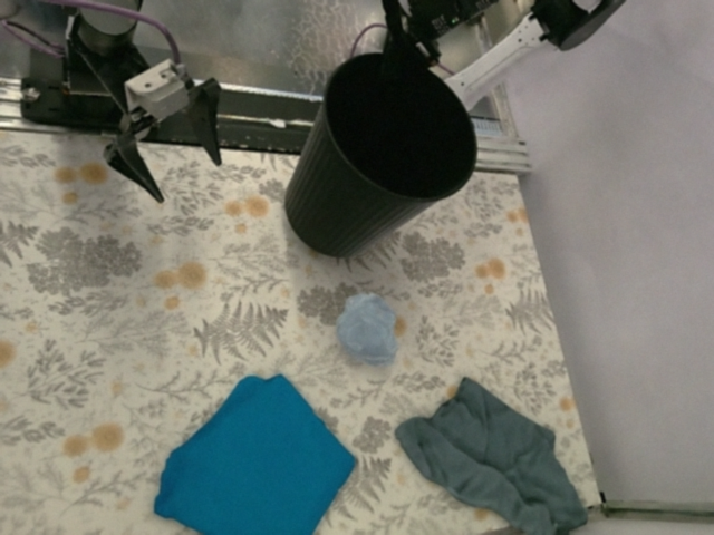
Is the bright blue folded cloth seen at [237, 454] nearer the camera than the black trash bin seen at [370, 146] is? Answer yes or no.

yes

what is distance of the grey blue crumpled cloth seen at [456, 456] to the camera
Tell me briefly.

That's 95.0cm.

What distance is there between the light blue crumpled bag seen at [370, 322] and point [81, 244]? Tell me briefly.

That's roughly 45.4cm.

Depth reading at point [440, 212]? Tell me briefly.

Estimated at 114.4cm.

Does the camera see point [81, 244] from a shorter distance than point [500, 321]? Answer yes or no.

yes

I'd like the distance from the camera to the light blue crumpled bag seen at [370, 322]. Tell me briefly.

It's about 89.6cm away.

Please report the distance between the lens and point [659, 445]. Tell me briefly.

Somewhere near 101.7cm.

